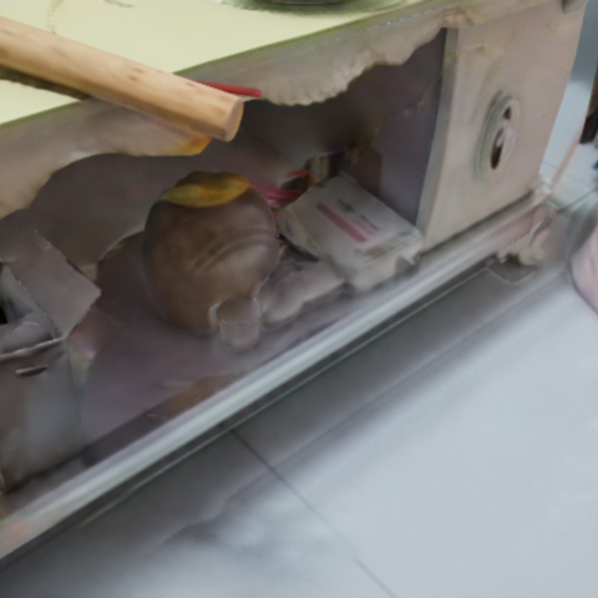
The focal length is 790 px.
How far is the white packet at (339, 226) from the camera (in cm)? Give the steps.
Real size ≈ 15.4 cm
Edges: (300, 195), (397, 272)
Apparent size = √((397 − 300)² + (272 − 195)²) = 124 px
Distance = focal length × real size ÷ apparent size = 790 × 15.4 ÷ 124 = 98.1 cm
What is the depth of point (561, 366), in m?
1.053
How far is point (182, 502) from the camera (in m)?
0.840
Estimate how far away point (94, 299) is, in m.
0.636
